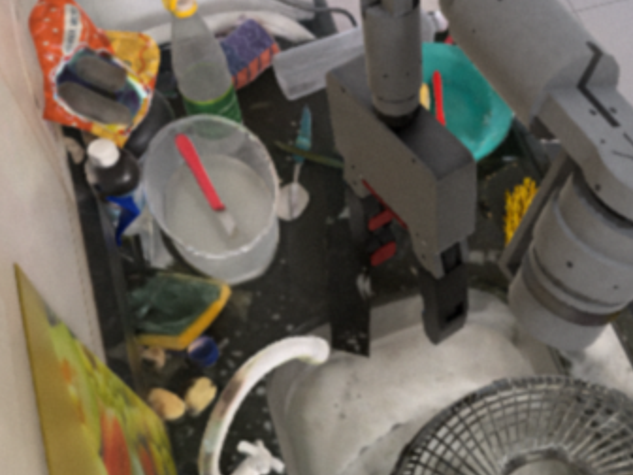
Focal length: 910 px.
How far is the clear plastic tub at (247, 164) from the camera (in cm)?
115.4
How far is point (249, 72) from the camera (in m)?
1.209
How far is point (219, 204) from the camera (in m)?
1.109
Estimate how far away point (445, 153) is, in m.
0.789
